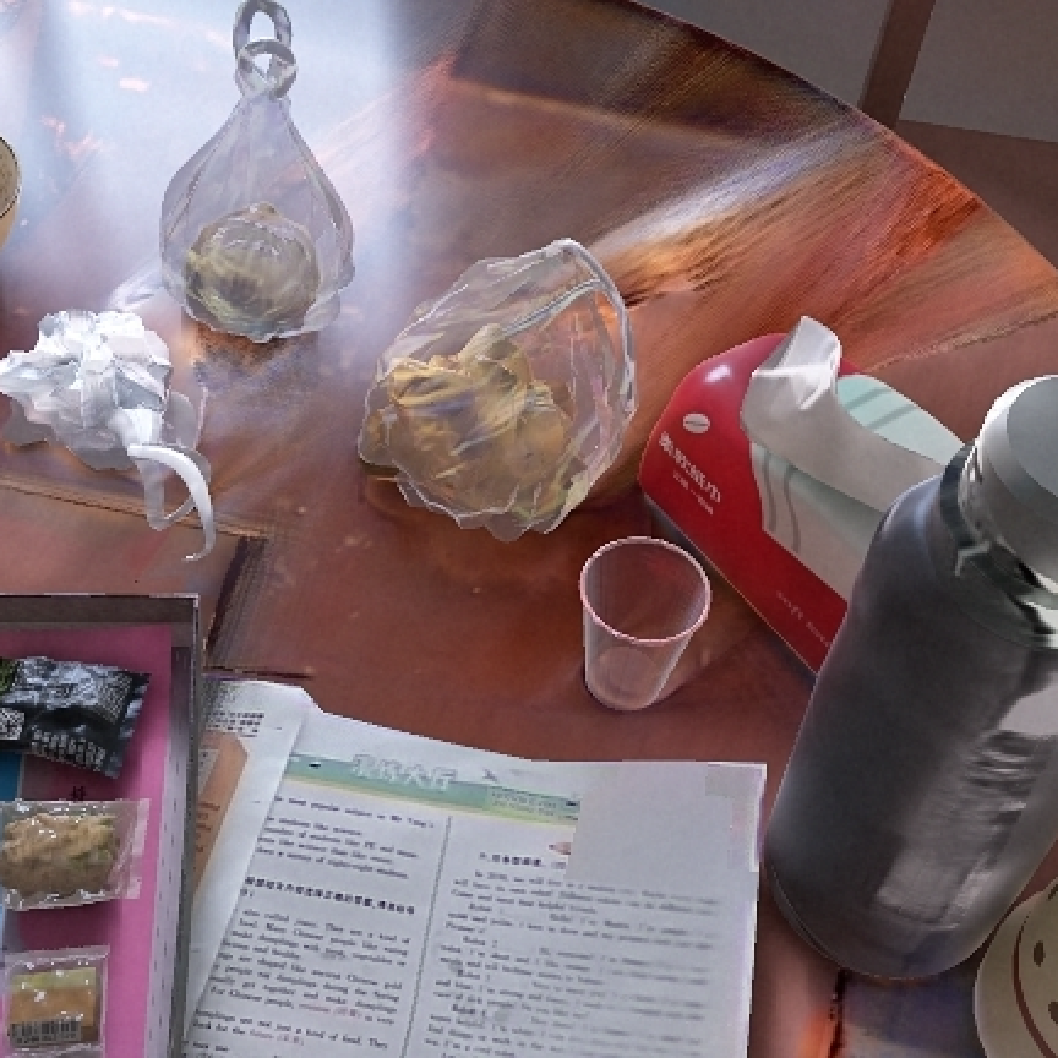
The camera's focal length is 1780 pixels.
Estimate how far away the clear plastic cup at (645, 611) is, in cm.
89.0
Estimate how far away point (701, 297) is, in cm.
106.0
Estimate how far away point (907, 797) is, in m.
0.691
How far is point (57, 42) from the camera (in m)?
1.146
